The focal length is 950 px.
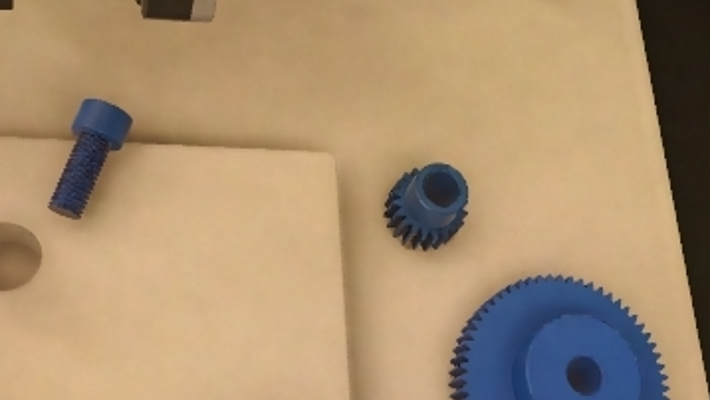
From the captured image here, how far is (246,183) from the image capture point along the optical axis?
25.0 centimetres

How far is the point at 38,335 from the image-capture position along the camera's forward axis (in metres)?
0.224

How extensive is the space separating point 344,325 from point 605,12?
0.151m

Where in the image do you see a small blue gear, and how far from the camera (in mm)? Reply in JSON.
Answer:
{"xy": [439, 187], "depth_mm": 265}

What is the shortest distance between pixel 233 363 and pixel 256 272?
0.95 inches

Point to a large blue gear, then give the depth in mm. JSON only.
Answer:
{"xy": [554, 339], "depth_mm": 245}

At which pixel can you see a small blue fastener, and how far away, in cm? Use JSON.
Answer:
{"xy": [104, 131], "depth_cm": 23.3}

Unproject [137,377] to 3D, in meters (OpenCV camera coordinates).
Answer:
(-0.051, 0.042, 0.225)

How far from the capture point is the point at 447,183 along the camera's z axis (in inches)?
10.27

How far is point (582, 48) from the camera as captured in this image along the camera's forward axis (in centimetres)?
31.0

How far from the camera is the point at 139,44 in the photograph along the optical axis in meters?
0.273

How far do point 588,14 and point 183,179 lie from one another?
15.1cm

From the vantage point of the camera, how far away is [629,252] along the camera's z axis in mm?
284

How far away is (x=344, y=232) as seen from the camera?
0.265m

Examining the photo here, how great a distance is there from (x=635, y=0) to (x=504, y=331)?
0.475 feet

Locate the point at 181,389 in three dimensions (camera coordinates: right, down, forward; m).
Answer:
(-0.041, 0.045, 0.226)

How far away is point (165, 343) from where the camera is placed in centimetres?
22.9
